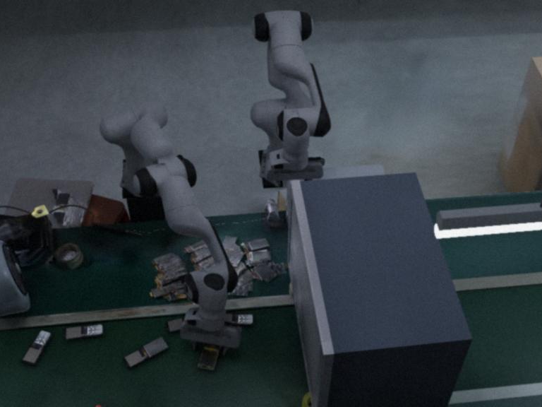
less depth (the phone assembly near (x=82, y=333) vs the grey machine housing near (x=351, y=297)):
The grey machine housing.
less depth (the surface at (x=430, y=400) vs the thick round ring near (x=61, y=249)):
The surface at (x=430, y=400).
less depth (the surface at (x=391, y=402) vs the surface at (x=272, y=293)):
The surface at (x=391, y=402).
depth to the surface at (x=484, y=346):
266 cm.
